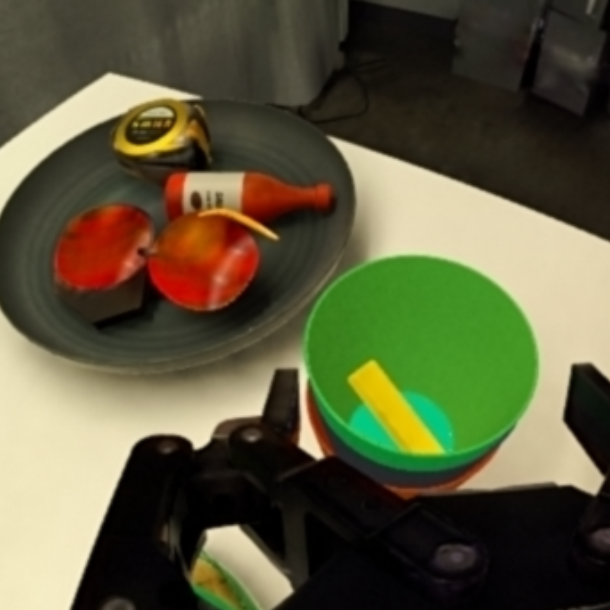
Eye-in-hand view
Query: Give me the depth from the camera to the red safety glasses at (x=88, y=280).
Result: 31.0 cm
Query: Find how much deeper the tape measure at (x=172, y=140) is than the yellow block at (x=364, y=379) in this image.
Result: 14.0 cm
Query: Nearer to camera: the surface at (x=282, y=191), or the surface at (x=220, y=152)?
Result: The surface at (x=282, y=191)
